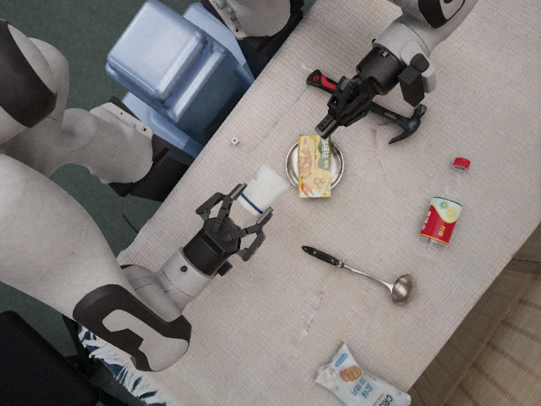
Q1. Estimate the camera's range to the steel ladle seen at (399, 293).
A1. That's 0.819 meters.

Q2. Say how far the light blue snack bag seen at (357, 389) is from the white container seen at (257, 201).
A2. I'd say 0.488 meters.

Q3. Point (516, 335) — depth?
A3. That's 0.879 meters.

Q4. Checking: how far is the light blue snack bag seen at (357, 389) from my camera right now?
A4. The light blue snack bag seen at (357, 389) sits about 0.834 meters away.

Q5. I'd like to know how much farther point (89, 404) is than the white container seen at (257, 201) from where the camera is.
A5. Roughly 0.583 meters.

